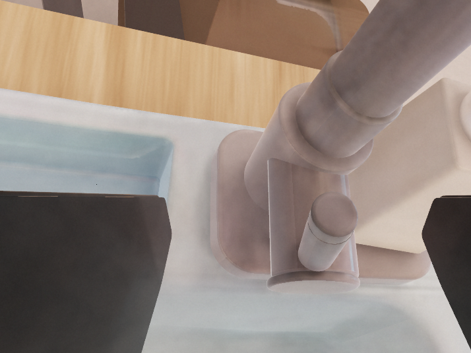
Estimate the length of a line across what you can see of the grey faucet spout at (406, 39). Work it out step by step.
Physical size: about 1.9 cm
Endpoints: (375, 5), (438, 73)
Apparent size = sqrt((438 - 375)^2 + (73 - 5)^2) = 93 px
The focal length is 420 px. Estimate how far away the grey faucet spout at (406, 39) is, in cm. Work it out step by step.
Depth = focal length * physical size / apparent size = 420 * 1.9 / 93 = 8.6 cm
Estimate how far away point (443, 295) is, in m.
0.170
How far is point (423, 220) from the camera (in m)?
0.132
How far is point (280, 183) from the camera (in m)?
0.117
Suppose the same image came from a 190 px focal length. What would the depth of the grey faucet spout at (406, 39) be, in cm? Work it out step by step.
Depth = focal length * physical size / apparent size = 190 * 1.9 / 93 = 3.9 cm
